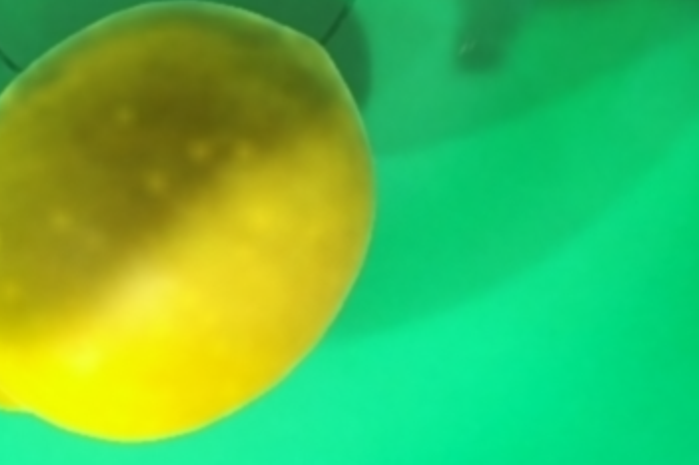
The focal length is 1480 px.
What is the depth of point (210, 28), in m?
0.181
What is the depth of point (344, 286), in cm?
18.8
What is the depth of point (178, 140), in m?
0.172
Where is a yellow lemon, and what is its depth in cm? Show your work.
Pixel: (192, 236)
Endpoints: (81, 30), (233, 410)
Size in the image = √((233 - 81)² + (410 - 30)²) = 409 px
Actual size ≈ 5.2 cm
Distance = focal length · actual size / size in the image = 1480 · 5.2 / 409 = 18.8 cm
